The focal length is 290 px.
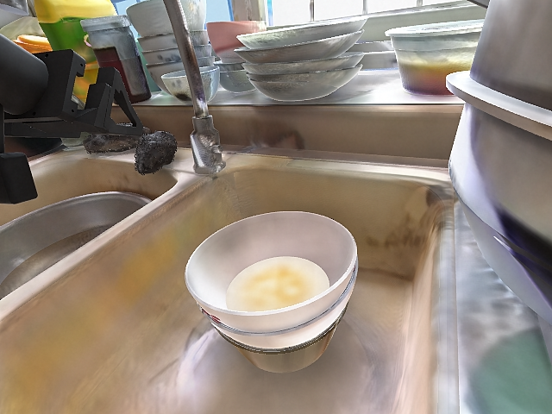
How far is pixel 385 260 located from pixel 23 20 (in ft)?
3.612

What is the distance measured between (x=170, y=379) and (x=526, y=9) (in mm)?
384

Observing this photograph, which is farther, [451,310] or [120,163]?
[120,163]

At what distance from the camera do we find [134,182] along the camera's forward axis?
1.671 feet

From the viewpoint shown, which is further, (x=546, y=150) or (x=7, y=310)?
(x=7, y=310)

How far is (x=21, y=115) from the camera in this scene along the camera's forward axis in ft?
0.850

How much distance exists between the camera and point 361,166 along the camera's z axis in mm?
384

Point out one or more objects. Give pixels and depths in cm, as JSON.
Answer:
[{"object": "steel tap spout", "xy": [175, 21], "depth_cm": 34.8}, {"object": "white plate", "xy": [287, 51], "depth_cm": 38.2}, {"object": "white bowl", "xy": [231, 279], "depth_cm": 32.0}]

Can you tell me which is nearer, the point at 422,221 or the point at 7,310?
the point at 7,310

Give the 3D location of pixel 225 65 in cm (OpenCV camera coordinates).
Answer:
(-9.6, -26.7, 54.9)

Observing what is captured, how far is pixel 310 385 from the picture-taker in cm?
28.1

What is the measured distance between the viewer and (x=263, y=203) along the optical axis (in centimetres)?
45.3

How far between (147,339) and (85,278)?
0.359ft

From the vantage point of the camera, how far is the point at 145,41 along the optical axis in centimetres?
56.3

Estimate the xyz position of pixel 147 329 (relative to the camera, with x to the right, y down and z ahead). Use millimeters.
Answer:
(-150, 142, 338)

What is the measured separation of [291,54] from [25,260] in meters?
0.515

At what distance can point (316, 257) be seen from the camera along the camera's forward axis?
12.80 inches

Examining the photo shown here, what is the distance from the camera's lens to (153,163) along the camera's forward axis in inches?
16.61
